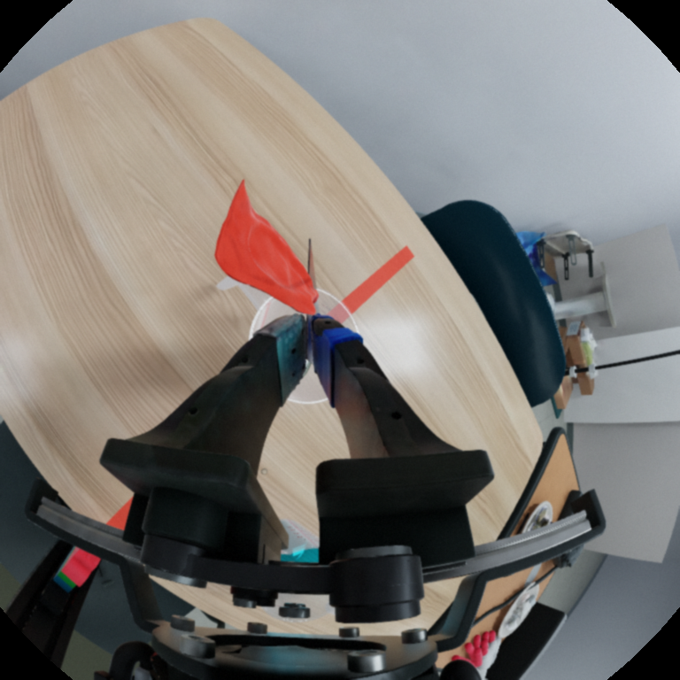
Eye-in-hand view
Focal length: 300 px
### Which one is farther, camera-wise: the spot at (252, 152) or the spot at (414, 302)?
The spot at (414, 302) is more distant.

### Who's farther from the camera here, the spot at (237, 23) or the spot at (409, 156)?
That's the spot at (409, 156).

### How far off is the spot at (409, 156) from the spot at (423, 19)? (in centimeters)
Estimated: 58.5 cm.

